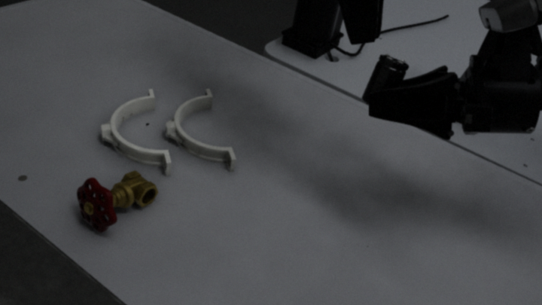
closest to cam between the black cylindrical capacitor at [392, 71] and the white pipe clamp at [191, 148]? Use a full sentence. From the camera's viewpoint, the closer of the black cylindrical capacitor at [392, 71] and the white pipe clamp at [191, 148] is the black cylindrical capacitor.
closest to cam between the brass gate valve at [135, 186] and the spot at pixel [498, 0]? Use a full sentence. From the camera's viewpoint, the closer of the brass gate valve at [135, 186] and the spot at pixel [498, 0] is the spot at pixel [498, 0].
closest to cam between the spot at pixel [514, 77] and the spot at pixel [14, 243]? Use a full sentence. From the camera's viewpoint, the closer of the spot at pixel [514, 77] and the spot at pixel [14, 243] is the spot at pixel [14, 243].
